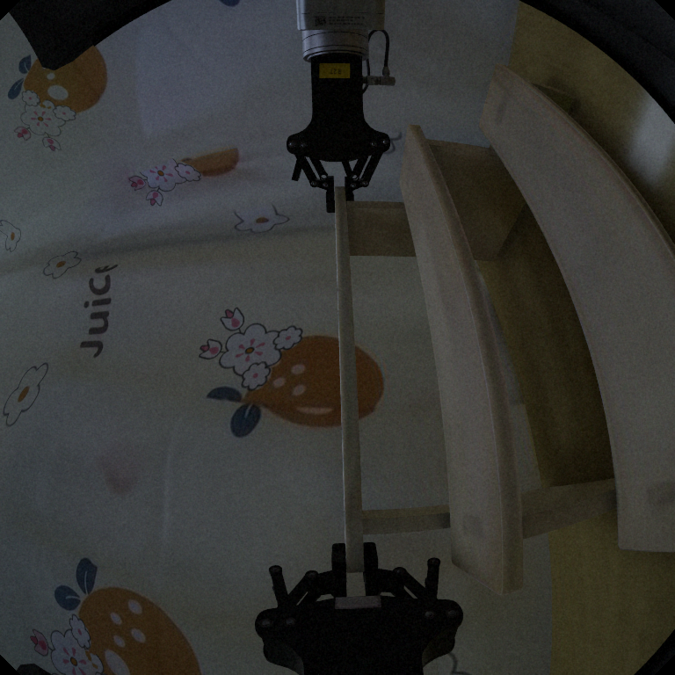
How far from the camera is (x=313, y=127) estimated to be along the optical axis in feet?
0.75

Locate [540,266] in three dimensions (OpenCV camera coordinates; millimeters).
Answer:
(181, -63, 241)

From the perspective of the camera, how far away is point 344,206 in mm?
256

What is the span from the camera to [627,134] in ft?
0.36

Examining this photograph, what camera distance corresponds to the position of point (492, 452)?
108mm

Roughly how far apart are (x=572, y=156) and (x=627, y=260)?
2.45 inches

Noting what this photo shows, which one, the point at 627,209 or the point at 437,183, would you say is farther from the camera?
the point at 437,183

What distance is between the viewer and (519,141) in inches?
6.04

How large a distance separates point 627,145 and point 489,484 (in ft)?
0.70

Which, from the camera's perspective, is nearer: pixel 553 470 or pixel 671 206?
pixel 671 206

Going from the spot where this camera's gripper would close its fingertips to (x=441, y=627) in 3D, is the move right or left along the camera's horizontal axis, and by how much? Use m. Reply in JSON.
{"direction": "right", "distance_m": 0.033}

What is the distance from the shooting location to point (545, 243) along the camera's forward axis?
22.8cm

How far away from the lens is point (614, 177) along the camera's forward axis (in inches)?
3.43

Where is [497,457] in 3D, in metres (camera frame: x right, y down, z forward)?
(0.060, 0.045, 0.105)

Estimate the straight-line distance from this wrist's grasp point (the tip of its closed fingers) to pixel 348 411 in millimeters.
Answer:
90

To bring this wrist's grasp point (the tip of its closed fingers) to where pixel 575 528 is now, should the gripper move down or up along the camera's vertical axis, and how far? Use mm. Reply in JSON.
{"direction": "down", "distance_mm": 21}

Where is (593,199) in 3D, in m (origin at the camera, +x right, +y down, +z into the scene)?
(0.118, -0.064, 0.104)

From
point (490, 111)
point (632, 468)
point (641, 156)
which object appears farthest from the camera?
point (490, 111)

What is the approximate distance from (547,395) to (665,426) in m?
0.18

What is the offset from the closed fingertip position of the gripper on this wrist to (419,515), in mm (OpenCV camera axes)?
(36, -31, -8)

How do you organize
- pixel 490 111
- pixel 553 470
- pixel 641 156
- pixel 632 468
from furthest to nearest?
1. pixel 553 470
2. pixel 490 111
3. pixel 641 156
4. pixel 632 468

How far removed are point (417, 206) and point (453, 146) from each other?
5.8 centimetres

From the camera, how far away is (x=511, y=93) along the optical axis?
14.5 centimetres

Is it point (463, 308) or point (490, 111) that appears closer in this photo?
point (463, 308)

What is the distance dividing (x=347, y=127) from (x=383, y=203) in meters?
0.07

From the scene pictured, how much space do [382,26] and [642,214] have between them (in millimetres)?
141

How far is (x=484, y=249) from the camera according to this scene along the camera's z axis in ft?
0.97
